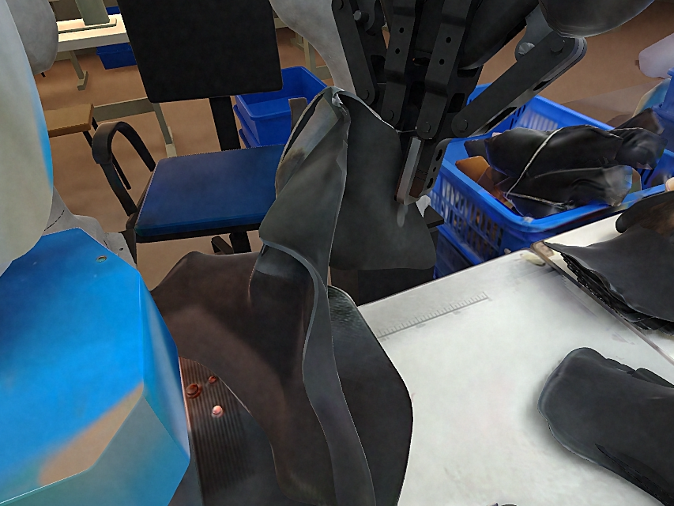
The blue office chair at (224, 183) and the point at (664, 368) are 1054 millimeters apart.
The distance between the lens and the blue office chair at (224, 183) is 1183 millimeters.
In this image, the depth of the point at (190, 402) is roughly 241 millimeters.
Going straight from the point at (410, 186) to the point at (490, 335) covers 320 millimeters.
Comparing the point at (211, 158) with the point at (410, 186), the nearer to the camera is the point at (410, 186).
